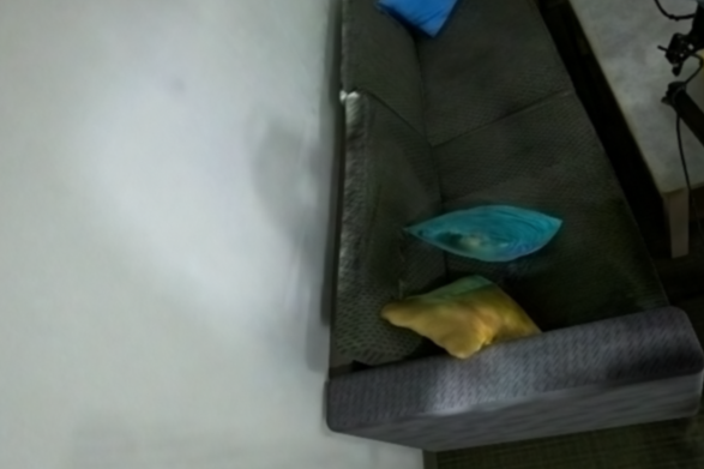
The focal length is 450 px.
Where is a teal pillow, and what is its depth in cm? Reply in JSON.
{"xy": [494, 226], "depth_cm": 102.8}
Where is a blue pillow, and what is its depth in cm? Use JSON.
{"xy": [428, 8], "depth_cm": 183.6}
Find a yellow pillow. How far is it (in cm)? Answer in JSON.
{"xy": [467, 330], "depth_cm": 91.4}
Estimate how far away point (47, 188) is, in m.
0.66
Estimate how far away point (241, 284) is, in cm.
94.7
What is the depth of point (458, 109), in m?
1.69
